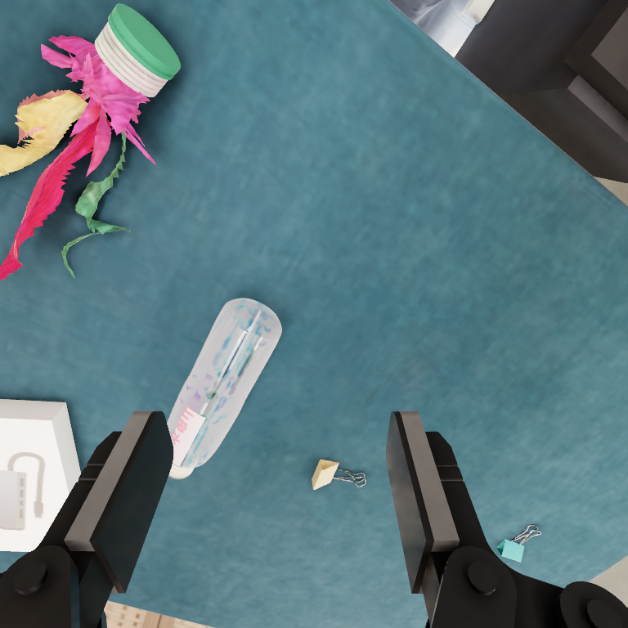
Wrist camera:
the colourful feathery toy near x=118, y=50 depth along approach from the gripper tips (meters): 0.182
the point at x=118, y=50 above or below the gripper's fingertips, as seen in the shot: above
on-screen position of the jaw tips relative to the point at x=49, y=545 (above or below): above
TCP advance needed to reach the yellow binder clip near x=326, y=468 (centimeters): 19.5
